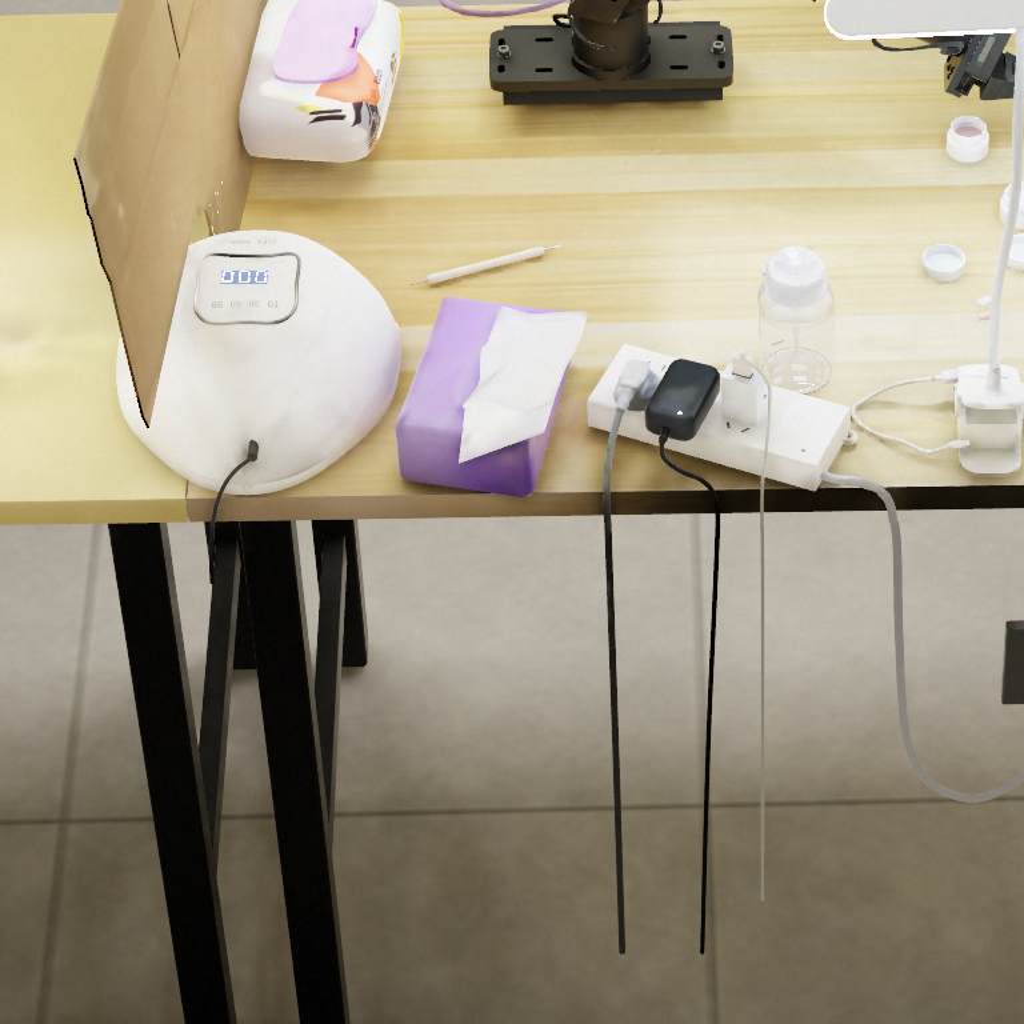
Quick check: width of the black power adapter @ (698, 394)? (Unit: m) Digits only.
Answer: 0.04
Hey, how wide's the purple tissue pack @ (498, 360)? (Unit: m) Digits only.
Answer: 0.11
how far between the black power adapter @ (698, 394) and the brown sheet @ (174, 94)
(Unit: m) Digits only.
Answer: 0.45
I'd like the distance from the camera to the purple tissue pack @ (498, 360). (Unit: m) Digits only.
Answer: 2.99
